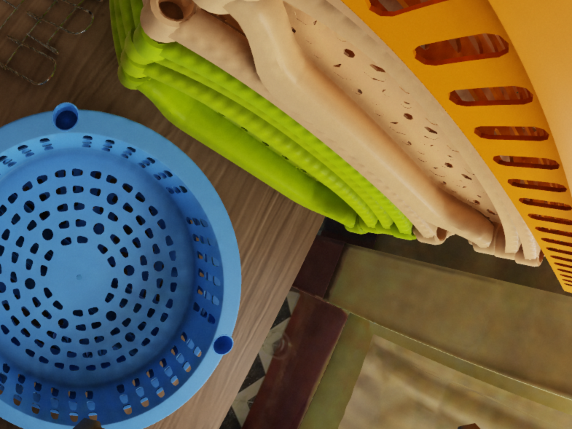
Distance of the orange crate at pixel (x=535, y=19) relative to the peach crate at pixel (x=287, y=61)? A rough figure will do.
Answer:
6 inches
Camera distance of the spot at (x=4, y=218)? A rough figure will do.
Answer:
10 inches
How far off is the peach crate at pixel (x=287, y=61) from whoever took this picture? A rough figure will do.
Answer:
7 inches
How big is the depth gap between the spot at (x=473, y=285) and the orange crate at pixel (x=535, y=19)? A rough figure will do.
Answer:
29 inches
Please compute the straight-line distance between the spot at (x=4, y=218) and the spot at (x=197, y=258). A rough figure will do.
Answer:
8 inches
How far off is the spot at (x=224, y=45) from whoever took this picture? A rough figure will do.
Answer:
7 inches
